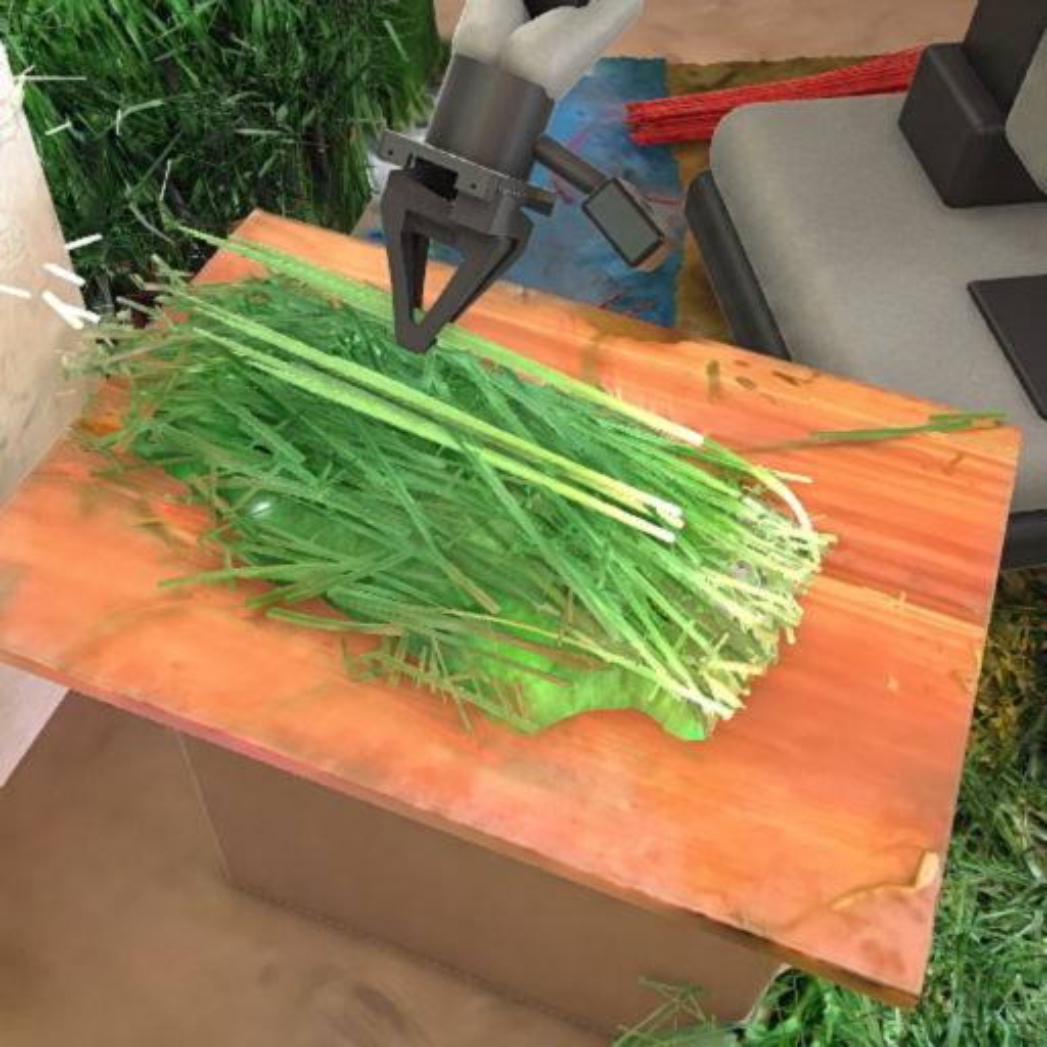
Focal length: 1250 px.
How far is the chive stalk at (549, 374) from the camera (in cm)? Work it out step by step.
Actual size ~ 14.7 cm
Endpoints: (441, 330), (703, 437)
Size in pixels = sqrt((703 - 441)**2 + (437 - 330)**2) = 283 px
Depth = focal length * actual size / size in pixels = 1250 * 14.7 / 283 = 64.9 cm
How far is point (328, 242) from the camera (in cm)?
89.1
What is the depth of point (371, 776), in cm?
63.2
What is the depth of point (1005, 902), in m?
0.89
